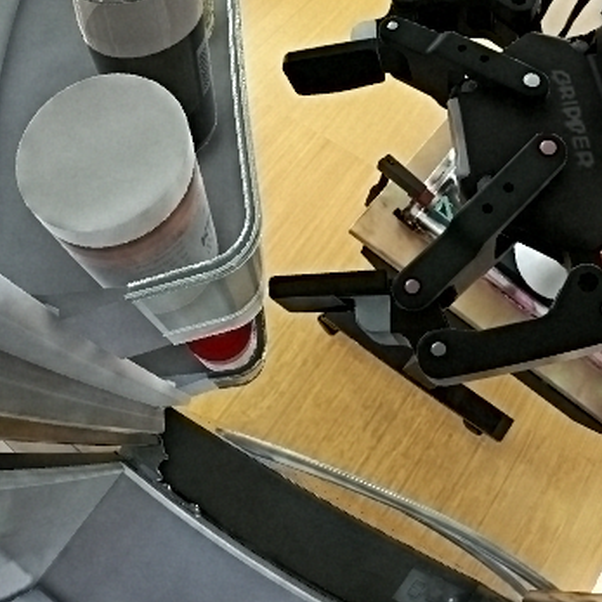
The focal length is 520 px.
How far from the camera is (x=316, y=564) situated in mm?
580

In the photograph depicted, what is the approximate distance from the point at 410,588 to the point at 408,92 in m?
1.678

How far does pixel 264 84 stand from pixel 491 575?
1.820 m

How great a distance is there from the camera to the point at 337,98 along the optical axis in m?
1.751

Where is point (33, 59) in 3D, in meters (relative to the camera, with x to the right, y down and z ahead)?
(-0.218, -0.182, 0.340)

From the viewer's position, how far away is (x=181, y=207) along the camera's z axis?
200 mm

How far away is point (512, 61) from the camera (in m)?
0.142

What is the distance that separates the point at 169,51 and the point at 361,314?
16.5 cm

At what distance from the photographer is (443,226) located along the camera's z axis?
811mm

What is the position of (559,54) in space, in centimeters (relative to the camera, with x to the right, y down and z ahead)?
(8.8, -8.0, 14.4)

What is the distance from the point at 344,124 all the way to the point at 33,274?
5.194ft

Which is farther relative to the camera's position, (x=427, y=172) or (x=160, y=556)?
(x=427, y=172)

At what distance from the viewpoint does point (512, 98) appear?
14.5cm

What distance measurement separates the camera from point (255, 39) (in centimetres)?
181.0

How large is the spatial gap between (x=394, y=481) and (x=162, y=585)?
3.299 ft

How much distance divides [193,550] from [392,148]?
58.69 inches

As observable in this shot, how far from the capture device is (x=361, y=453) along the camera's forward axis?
4.707 feet

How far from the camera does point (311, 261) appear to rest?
1.581m

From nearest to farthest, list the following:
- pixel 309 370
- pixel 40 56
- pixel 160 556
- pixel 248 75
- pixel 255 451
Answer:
pixel 40 56
pixel 160 556
pixel 255 451
pixel 309 370
pixel 248 75

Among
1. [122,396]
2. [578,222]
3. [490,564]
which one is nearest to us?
[578,222]

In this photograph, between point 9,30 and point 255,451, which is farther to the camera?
point 255,451

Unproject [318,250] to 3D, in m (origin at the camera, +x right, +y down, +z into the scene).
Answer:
(0.054, -0.156, 1.591)

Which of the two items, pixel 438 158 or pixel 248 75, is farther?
pixel 248 75
